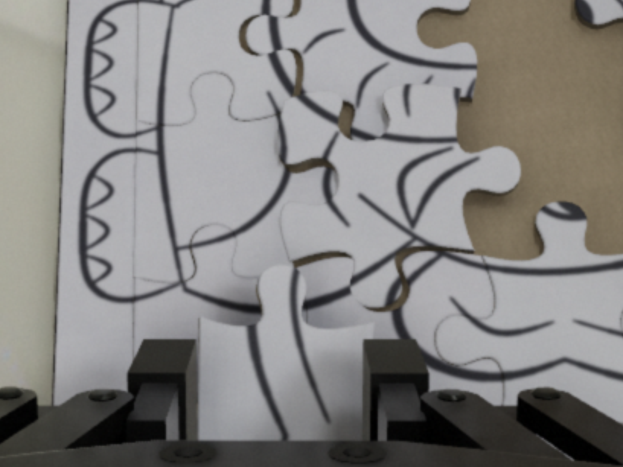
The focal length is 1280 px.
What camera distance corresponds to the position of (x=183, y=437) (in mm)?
152

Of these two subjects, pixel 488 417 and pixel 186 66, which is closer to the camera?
pixel 488 417

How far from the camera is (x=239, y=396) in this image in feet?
0.576

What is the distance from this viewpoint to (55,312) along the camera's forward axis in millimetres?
202

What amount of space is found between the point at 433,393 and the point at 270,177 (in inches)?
2.84

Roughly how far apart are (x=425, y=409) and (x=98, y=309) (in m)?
0.077

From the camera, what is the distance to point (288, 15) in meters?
0.218

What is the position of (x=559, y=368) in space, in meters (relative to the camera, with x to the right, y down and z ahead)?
(0.037, 0.020, 0.190)

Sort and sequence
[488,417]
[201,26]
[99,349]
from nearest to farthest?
[488,417] < [99,349] < [201,26]

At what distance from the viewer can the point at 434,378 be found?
19.1 centimetres

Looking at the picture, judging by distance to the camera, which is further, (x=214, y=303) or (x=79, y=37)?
(x=79, y=37)

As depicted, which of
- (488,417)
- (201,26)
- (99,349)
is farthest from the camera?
(201,26)

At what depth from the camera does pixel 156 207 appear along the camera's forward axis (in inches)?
8.09

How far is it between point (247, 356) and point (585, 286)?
54 mm

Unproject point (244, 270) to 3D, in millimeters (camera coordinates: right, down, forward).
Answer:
(-10, 6, 200)

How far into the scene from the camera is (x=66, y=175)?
0.209m

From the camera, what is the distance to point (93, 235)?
20.5cm

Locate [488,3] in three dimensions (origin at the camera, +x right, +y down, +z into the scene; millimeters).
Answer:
(30, -39, 218)

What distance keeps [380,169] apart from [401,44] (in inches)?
0.94

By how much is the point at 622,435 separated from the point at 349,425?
0.055 m

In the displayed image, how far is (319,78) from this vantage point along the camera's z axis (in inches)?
8.37

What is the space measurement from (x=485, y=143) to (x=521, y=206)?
0.012 m

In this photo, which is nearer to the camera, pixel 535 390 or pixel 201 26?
pixel 535 390
